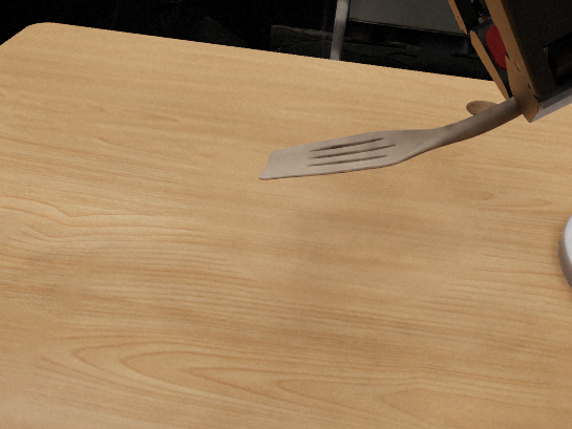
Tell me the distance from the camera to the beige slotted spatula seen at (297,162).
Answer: 0.351 m or so.
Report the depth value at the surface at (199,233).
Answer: Roughly 0.424 m.
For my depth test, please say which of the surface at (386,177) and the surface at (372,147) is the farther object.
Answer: The surface at (386,177) is further away.
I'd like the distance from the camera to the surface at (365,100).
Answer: Approximately 0.620 m.
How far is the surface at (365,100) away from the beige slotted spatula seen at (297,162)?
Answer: I get 0.295 m.
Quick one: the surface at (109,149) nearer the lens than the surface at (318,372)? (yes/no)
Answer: No
